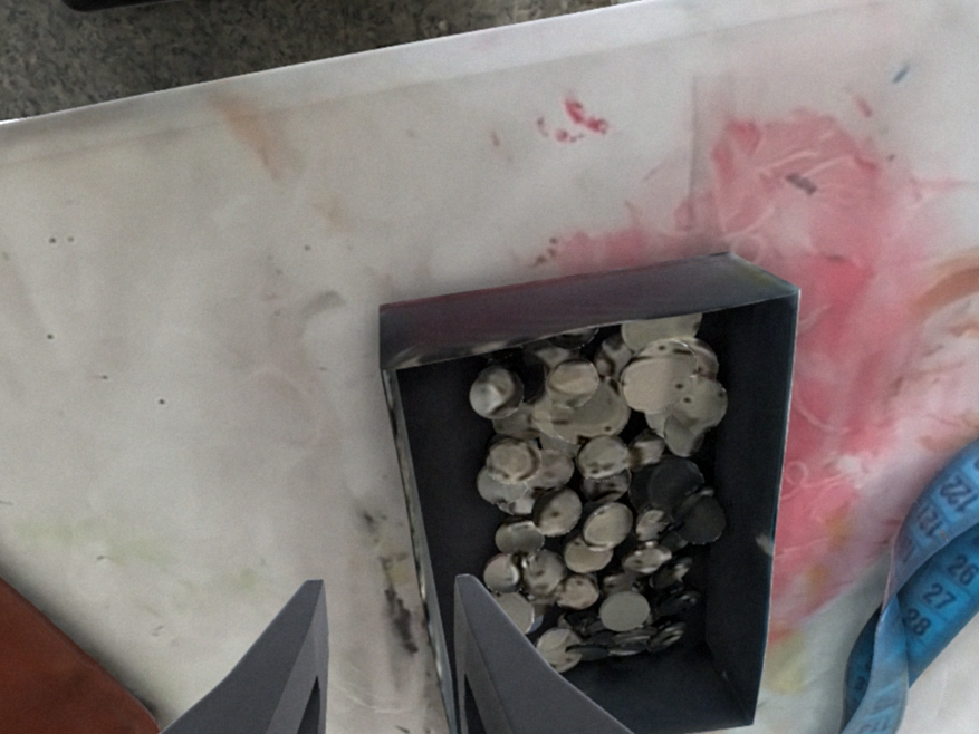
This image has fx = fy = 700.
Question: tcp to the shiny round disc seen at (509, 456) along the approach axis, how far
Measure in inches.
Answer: The shiny round disc seen at (509, 456): 2.4 in.

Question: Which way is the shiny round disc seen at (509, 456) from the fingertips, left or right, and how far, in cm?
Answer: Close to 3.0 cm right.

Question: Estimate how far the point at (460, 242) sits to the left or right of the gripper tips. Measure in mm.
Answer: Estimate: 17 mm right.

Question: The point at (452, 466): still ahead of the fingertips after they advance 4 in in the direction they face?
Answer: no

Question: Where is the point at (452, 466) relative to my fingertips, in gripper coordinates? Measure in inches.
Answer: Shift 0.6 in right, 0.6 in down and 2.6 in forward.

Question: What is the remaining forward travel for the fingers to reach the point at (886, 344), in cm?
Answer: Roughly 6.8 cm.

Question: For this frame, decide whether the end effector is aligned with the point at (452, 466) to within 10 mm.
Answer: no

